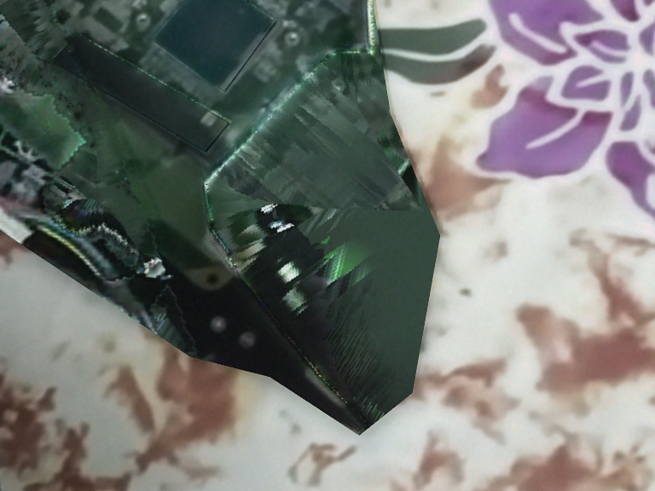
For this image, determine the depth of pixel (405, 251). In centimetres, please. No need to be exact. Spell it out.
Twenty-nine centimetres.
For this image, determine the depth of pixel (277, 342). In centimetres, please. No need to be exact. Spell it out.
Twenty-nine centimetres.
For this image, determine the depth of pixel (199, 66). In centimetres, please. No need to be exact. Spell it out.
Thirty centimetres.
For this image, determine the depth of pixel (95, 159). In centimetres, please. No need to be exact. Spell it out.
Thirty centimetres.
